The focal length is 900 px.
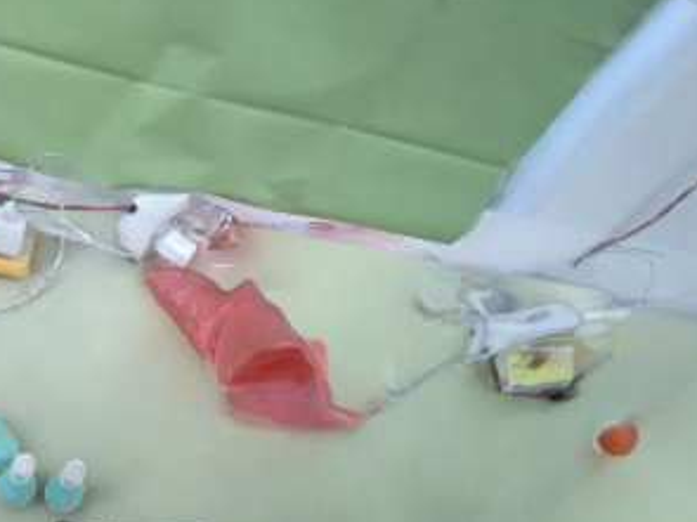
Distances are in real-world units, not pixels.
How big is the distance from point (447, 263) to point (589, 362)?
0.797 feet

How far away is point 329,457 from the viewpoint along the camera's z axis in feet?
3.374

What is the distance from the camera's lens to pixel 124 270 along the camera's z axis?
3.422ft

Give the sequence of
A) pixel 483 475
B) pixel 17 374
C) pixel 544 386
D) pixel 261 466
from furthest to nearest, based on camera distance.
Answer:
pixel 544 386 → pixel 483 475 → pixel 261 466 → pixel 17 374

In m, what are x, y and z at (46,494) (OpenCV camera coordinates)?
(-0.296, 0.229, 0.857)

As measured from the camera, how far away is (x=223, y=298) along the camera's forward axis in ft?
3.286

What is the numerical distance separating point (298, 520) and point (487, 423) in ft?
0.986

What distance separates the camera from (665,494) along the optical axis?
1208 mm

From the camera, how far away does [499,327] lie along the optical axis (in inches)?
47.32

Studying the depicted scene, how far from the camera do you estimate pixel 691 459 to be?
1.261 m

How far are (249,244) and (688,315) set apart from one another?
2.356 ft

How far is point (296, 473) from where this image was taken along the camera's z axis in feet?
3.281

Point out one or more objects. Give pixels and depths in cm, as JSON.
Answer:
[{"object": "red bag", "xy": [289, 390], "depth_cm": 103.4}, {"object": "white charger", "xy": [3, 220], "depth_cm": 91.7}]

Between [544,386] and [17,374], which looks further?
[544,386]

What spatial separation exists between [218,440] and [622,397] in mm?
599

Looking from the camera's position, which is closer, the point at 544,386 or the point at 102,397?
the point at 102,397

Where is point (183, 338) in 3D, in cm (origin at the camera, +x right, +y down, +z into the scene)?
(-19.2, 9.1, 102.9)

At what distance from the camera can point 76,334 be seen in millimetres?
977
